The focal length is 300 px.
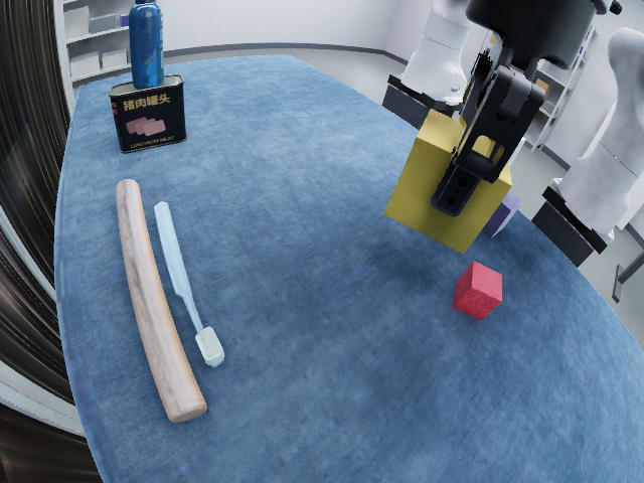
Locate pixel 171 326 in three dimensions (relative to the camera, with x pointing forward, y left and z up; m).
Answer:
(0.182, 0.102, -0.058)

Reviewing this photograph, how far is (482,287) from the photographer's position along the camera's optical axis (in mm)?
241

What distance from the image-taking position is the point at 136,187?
262 millimetres

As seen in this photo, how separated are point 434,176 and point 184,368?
20.1 centimetres

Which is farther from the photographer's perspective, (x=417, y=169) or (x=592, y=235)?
(x=592, y=235)

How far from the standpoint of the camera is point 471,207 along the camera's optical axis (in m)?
0.187

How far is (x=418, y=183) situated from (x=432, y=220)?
0.031m

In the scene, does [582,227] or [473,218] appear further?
[582,227]

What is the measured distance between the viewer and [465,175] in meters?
0.162

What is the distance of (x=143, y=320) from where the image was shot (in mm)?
175

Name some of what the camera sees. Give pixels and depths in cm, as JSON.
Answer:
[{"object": "red cube", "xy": [484, 290], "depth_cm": 23.9}, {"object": "black tin can", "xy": [161, 127], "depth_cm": 33.2}, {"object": "blue spray bottle", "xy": [152, 54], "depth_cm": 26.0}, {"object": "white toothbrush", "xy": [163, 218], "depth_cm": 26.3}, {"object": "wooden rod", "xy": [149, 303], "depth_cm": 18.3}]

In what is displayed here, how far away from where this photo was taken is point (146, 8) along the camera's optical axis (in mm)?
216

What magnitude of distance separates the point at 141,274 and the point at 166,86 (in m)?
0.237

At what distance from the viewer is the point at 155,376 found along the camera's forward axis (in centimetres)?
15.6

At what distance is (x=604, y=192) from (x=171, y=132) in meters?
0.711

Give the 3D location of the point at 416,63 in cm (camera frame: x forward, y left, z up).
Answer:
(64.4, -23.6, 44.5)

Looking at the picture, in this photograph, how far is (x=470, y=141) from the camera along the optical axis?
0.430ft

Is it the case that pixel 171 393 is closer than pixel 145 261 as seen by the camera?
Yes
